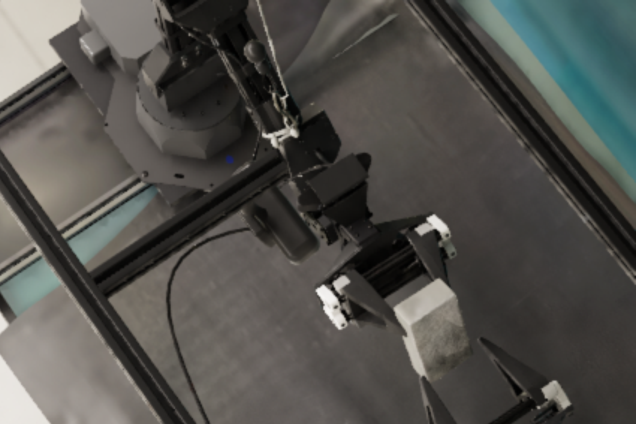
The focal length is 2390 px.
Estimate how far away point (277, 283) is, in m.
2.790
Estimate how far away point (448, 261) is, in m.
2.786
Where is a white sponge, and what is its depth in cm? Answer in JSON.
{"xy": [433, 309], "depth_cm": 239.5}
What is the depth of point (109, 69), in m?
2.876
